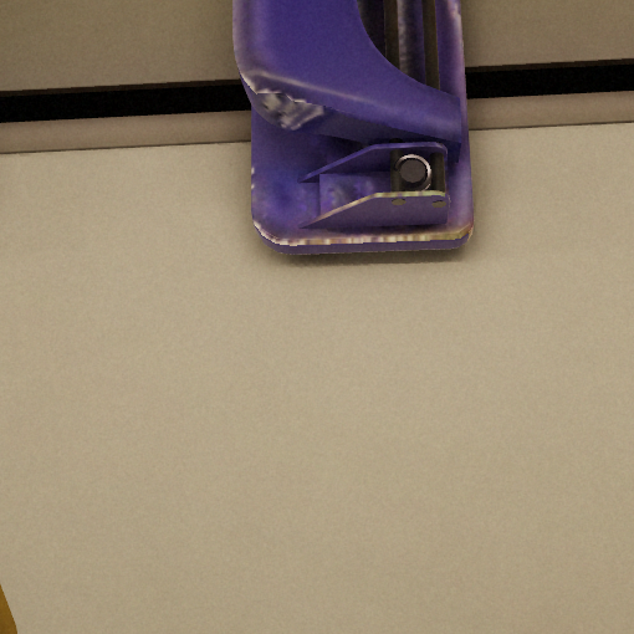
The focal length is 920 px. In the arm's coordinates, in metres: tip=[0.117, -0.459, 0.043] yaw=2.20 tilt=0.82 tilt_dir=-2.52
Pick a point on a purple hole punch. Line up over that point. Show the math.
Purple hole punch: at (381, 169)
Spot straight below the gripper: (391, 590)
Gap right in the image ≈ 0.003 m
Gap up in the image ≈ 0.091 m
Image right, in the arm's axes = (cos(yaw), sin(yaw)) = (cos(2.20), sin(2.20)) = (-0.589, 0.808)
Image up, in the arm's axes = (-sin(yaw), cos(yaw)) = (-0.808, -0.589)
Move = gap right × image right + gap up × image up = 0.003 × (-0.589, 0.808) + 0.091 × (-0.808, -0.589) = (-0.075, -0.051) m
New position = tip + move = (0.117, -0.459) + (-0.075, -0.051) = (0.042, -0.510) m
Distance to move = √((-0.075)² + (-0.051)²) = 0.091 m
Lined up already (within 0.02 m)? 0.091 ≥ 0.02, so no
